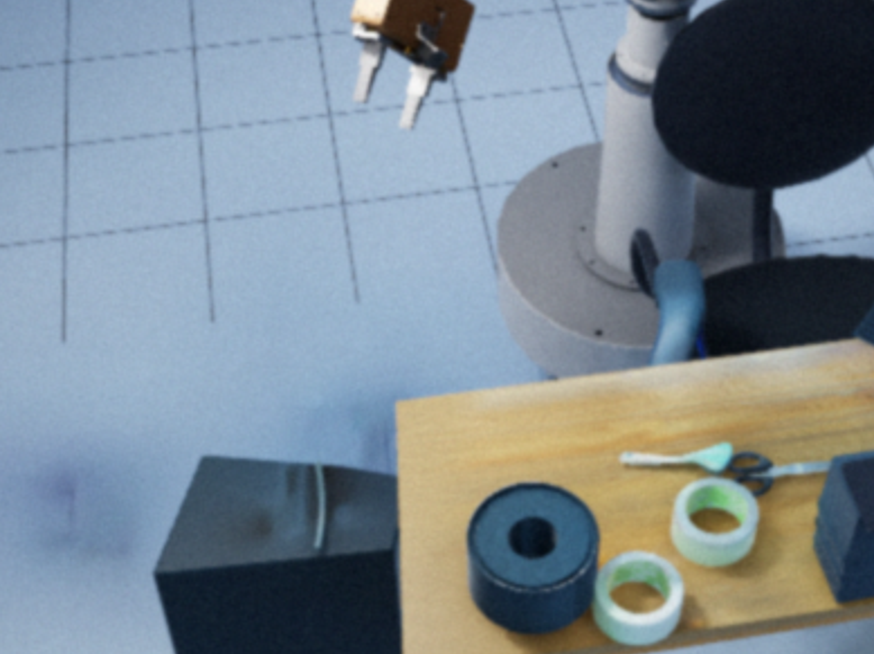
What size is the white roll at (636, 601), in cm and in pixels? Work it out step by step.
Physical span ≈ 11.2 cm
Endpoints: (631, 644), (643, 552)
Span in pixels = √((643 − 631)² + (644 − 552)²) = 93 px
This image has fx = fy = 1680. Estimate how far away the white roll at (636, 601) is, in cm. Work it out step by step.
Depth = focal length × physical span / span in pixels = 1680 × 11.2 / 93 = 202.3 cm
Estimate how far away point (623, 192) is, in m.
2.926
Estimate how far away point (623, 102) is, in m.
2.791
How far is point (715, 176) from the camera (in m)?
2.792
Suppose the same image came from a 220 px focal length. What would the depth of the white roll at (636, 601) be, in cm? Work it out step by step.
Depth = focal length × physical span / span in pixels = 220 × 11.2 / 93 = 26.5 cm
